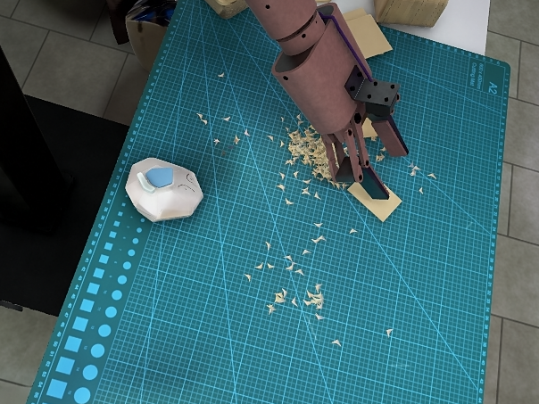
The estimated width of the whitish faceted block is 8.1 centimeters.
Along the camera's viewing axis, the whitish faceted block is 52.9 centimeters out.
